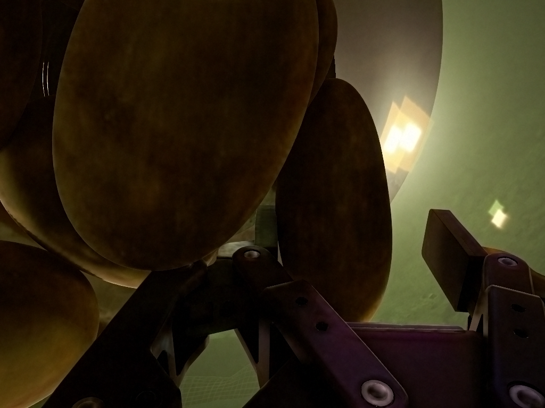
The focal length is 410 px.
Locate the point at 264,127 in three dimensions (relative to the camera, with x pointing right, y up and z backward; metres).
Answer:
(-0.002, 0.014, -0.076)

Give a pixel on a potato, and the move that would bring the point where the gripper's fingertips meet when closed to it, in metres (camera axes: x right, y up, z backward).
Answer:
(207, 105), offset (-0.042, 0.025, 0.101)

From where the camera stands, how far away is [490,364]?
7.6 cm

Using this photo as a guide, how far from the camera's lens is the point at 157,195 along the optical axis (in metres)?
0.075

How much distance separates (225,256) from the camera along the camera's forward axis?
0.127 metres

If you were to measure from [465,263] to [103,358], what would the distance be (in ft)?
0.347

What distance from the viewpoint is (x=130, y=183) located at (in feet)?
0.243

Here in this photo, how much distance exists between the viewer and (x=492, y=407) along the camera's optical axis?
0.069 m

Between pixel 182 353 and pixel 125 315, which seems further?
pixel 182 353

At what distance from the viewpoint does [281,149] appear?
0.084 m

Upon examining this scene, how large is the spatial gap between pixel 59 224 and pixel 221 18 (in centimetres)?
7.9

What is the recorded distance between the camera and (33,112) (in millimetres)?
111

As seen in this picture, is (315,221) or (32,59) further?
(315,221)

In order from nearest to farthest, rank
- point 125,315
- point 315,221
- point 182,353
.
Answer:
point 125,315
point 182,353
point 315,221

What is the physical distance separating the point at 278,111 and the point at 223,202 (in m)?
0.021

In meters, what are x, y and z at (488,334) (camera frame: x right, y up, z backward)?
(0.045, -0.027, -0.085)

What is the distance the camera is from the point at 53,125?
81 mm

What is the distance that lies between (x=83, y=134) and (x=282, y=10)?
0.135 feet
